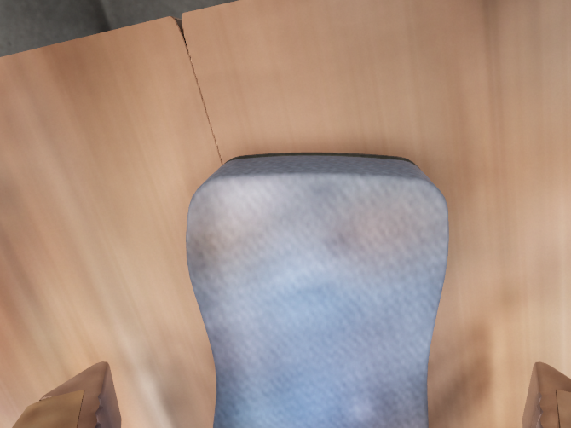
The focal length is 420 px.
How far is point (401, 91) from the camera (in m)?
0.133
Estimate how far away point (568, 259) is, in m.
0.154
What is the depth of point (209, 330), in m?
0.126
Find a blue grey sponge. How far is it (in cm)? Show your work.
Pixel: (317, 260)
Opposite edges: (198, 307), (437, 307)
Size in the image = 437 − 198 = 239 px
Real size ≈ 7.1 cm
Depth = focal length × real size ÷ size in the image = 420 × 7.1 ÷ 239 = 12.5 cm
